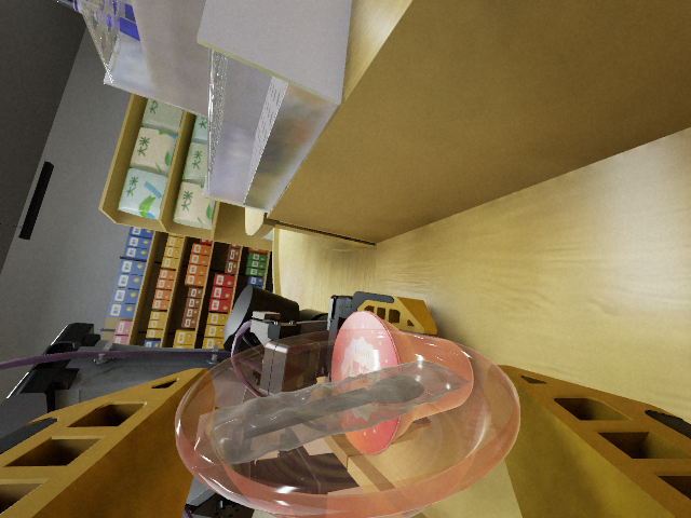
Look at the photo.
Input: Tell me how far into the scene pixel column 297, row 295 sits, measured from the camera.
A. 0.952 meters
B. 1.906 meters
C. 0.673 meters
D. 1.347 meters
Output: C. 0.673 meters
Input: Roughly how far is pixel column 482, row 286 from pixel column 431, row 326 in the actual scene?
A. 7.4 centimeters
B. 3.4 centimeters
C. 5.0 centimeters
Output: C. 5.0 centimeters
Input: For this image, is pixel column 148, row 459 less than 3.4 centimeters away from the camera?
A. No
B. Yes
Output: A. No
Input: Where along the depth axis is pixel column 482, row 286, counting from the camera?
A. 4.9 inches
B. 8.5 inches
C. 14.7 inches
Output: B. 8.5 inches
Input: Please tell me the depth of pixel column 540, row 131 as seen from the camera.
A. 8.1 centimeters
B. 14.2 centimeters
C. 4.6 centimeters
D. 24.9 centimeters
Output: B. 14.2 centimeters
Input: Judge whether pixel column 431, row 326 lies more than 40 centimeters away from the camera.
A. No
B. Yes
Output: A. No
